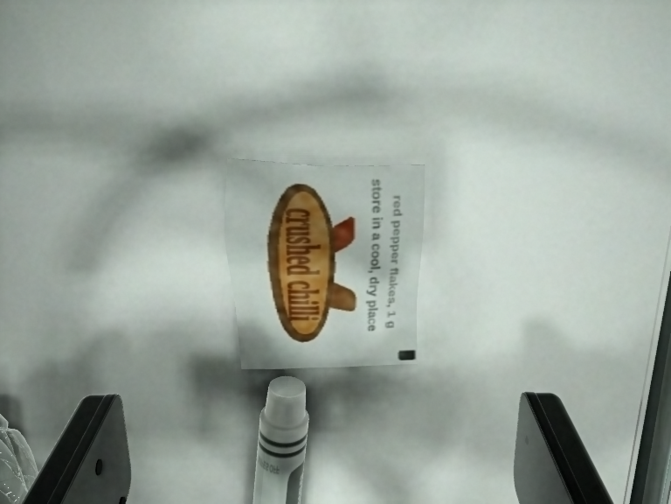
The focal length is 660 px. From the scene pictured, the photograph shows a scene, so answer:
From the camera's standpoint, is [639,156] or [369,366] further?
[369,366]

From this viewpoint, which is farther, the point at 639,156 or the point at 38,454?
the point at 38,454

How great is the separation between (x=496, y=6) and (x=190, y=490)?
0.167 metres

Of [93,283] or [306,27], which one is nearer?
[306,27]

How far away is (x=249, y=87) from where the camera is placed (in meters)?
0.159

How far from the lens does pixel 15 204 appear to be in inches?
6.73

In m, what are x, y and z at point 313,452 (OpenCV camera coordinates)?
(-0.007, 0.062, 0.205)

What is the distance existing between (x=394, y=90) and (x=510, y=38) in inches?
1.14

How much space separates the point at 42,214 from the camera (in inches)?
6.78

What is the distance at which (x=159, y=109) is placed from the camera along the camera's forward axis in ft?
0.528

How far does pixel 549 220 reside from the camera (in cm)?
17.3

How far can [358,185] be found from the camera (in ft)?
0.543

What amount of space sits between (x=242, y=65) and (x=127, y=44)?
2.7cm

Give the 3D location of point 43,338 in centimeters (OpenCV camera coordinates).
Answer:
(-8.3, 2.4, 18.8)

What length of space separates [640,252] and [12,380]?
0.590ft

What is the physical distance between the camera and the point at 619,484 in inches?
8.28

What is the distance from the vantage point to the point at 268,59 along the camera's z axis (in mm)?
156
